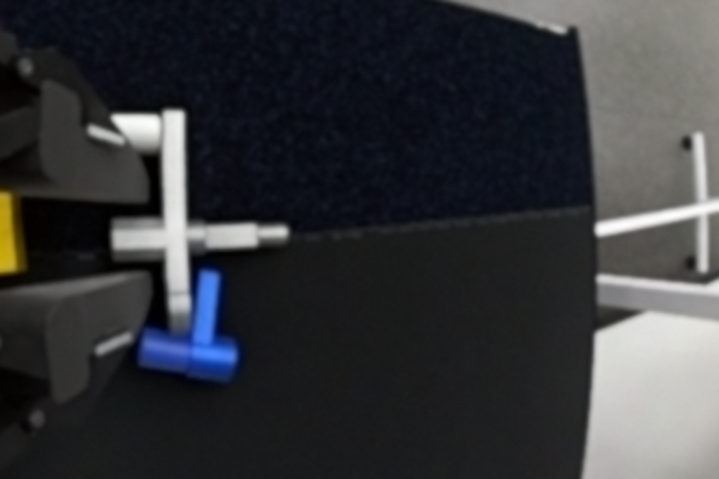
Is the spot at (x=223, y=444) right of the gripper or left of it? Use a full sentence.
To center on the spot at (x=223, y=444), the arm must translate right.
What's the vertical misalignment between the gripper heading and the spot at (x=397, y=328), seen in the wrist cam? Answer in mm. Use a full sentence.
The tool-frame vertical offset from the gripper line to the spot at (x=397, y=328) comes out to 47 millimeters down.
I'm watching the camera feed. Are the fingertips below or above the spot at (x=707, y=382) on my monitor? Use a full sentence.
In the photo, the fingertips are above the spot at (x=707, y=382).
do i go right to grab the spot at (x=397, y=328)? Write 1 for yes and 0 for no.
1
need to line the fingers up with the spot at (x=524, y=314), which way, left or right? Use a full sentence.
The spot at (x=524, y=314) is positioned to the gripper's right.
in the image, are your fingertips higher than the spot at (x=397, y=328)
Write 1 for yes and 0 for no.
1.
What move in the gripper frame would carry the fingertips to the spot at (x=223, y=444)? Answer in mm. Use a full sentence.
In gripper coordinates, the offset from the fingertips to the spot at (x=223, y=444) is 26 millimeters right, 97 millimeters down and 24 millimeters forward.
